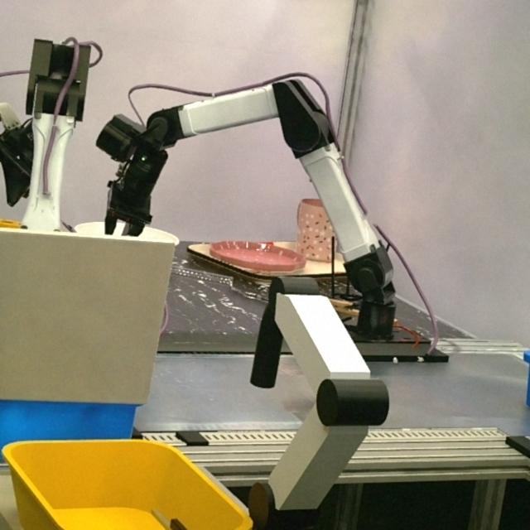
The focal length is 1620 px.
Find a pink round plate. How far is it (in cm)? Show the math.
Location: (248, 256)
Endpoints: (209, 250), (306, 263)
Size in the image = sqrt((306 - 209)**2 + (263 - 250)**2) = 98 px
Real size ~ 19.5 cm
Depth = focal length * real size / size in the image = 1620 * 19.5 / 98 = 322.3 cm
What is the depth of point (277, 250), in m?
3.36
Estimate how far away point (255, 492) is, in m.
1.69
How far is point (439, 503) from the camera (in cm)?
430.1
